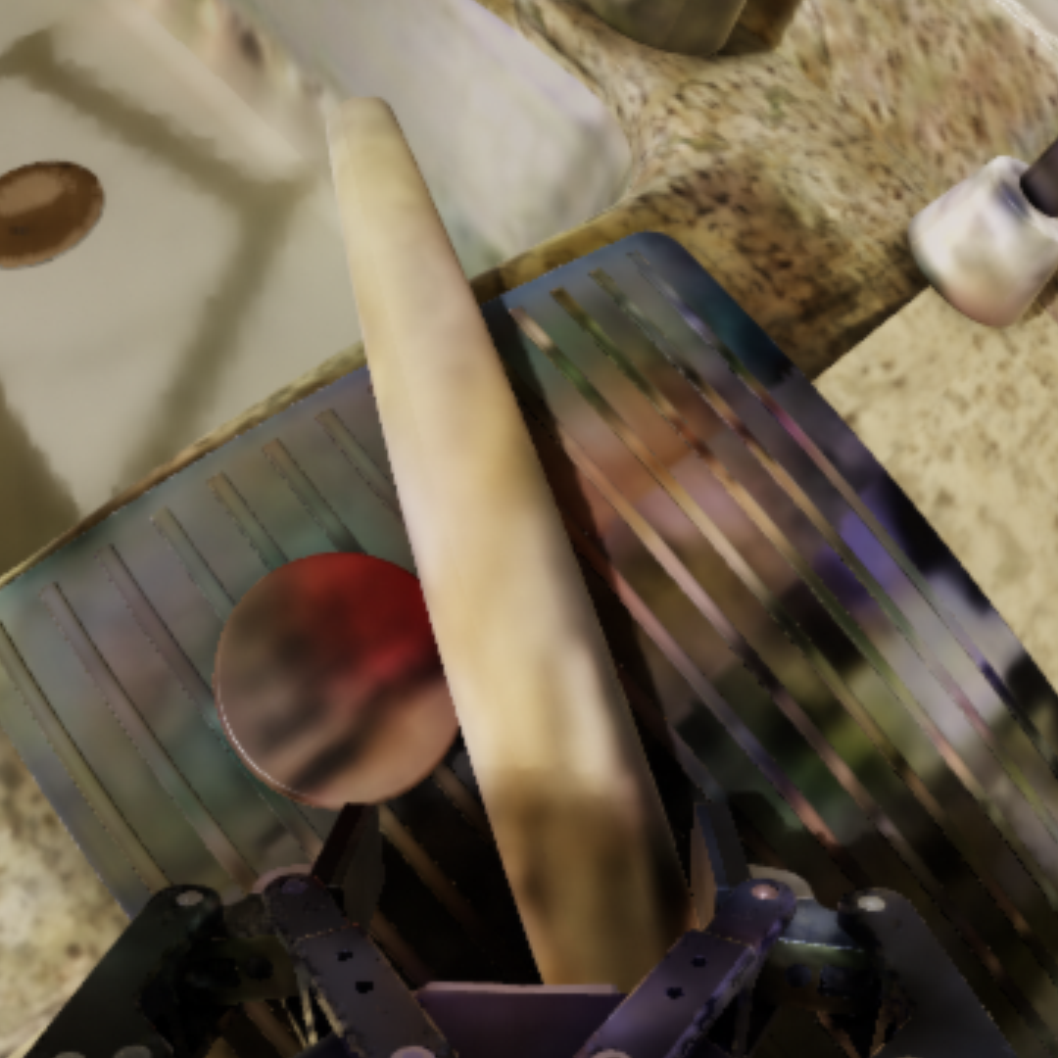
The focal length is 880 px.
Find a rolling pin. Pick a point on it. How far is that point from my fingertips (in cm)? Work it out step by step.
Where the fingertips would meet: at (537, 827), depth: about 20.5 cm
Rolling pin: at (501, 536), depth: about 20.5 cm
Forward = object depth - fingertip depth = 20.5 - 20.5 = 0.0 cm
Right of the fingertips: about -0.8 cm
Down from the fingertips: about -6.9 cm
Distance = sqrt(forward^2 + right^2 + down^2) = sqrt(0.0^2 + (-0.8)^2 + (-6.9)^2) = 6.9 cm
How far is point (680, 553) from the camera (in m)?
0.270
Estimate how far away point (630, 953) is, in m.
0.184
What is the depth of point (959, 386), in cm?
35.6
